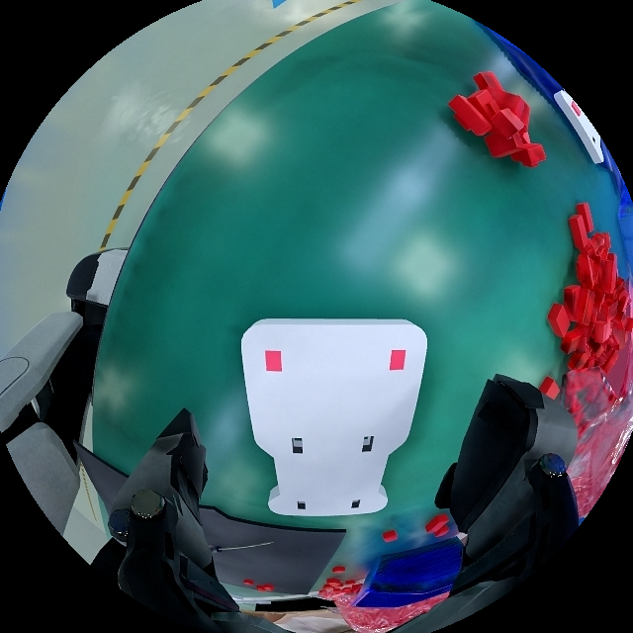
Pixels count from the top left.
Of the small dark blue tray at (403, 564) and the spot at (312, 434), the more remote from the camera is the small dark blue tray at (403, 564).
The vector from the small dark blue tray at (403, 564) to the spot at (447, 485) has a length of 19.7 centimetres.
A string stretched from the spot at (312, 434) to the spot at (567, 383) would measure 18.8 centimetres.
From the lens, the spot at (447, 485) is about 6.8 centimetres away.
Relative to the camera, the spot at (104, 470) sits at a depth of 11.6 centimetres.
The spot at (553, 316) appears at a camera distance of 8.5 centimetres.
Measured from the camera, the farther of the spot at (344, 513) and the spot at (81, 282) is the spot at (81, 282).
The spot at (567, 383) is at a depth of 9.3 centimetres.
